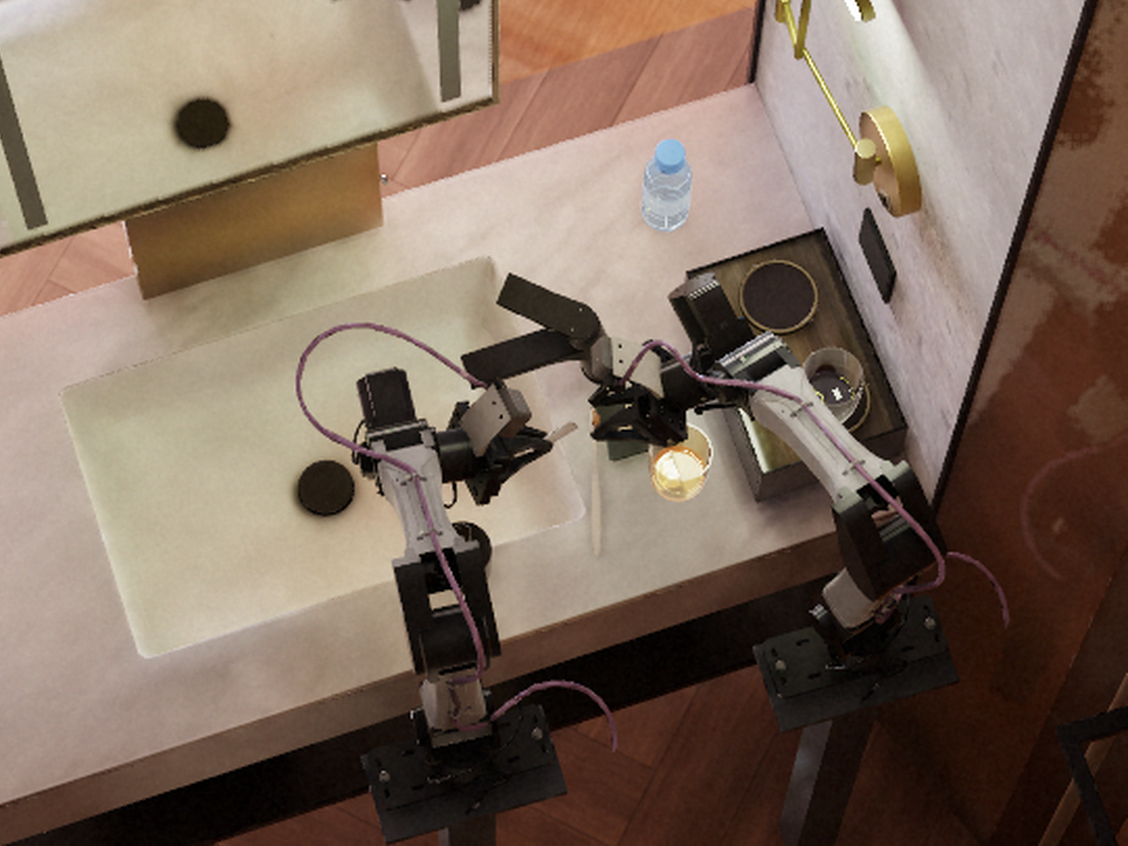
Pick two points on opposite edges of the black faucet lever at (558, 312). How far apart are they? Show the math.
Physical size ≈ 12.2 cm
Edge pixels: (502, 285), (598, 332)
Apparent size = √((598 − 502)² + (332 − 285)²) = 107 px
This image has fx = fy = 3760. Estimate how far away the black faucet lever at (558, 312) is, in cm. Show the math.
Depth = focal length × physical size / apparent size = 3760 × 12.2 / 107 = 428.7 cm
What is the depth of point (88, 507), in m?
4.336
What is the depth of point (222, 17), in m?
3.874
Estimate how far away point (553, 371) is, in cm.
439.7
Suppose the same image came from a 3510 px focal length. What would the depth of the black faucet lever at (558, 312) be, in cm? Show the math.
Depth = focal length × physical size / apparent size = 3510 × 12.2 / 107 = 400.2 cm
